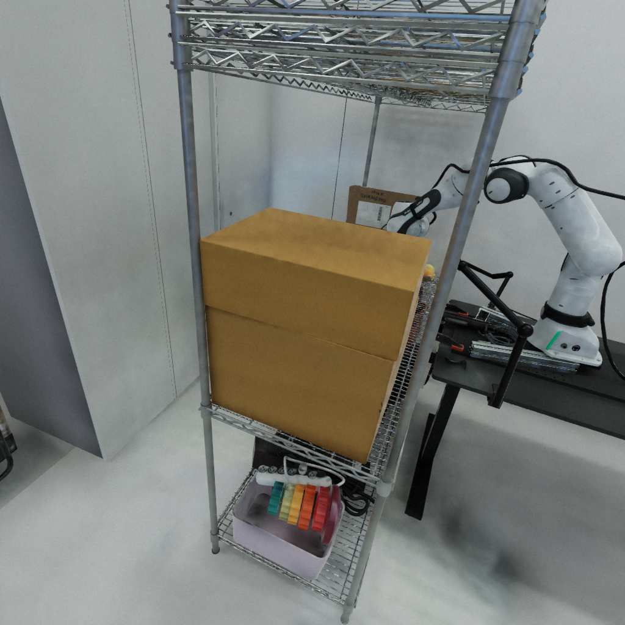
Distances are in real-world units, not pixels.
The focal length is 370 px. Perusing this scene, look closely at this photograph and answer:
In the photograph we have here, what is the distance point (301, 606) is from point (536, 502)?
111.3 cm

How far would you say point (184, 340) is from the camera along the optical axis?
1.891 metres

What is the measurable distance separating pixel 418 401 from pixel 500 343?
0.924 metres

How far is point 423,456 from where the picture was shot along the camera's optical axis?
164.2 centimetres

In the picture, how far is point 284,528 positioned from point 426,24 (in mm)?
1411

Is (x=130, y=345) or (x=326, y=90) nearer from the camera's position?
(x=130, y=345)

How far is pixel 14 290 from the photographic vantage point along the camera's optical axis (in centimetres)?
127.7

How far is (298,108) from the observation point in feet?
6.274

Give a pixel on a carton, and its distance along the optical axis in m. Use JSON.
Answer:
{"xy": [296, 279], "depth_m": 0.712}

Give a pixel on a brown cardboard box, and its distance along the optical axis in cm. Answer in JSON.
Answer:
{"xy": [352, 406], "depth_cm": 80.5}

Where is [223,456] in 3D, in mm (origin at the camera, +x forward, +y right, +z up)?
(1665, -407, -657)

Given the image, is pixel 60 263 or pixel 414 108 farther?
pixel 414 108

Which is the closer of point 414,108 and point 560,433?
point 414,108

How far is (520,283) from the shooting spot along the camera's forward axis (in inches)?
73.22

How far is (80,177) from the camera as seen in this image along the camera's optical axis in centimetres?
114.5

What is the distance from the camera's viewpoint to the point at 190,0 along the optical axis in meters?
0.558

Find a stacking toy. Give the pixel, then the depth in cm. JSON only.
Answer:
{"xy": [323, 509], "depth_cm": 113.8}

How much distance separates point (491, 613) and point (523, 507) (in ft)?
1.650

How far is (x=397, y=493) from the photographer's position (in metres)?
1.587

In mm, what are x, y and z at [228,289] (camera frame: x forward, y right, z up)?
(787, -181, 49)
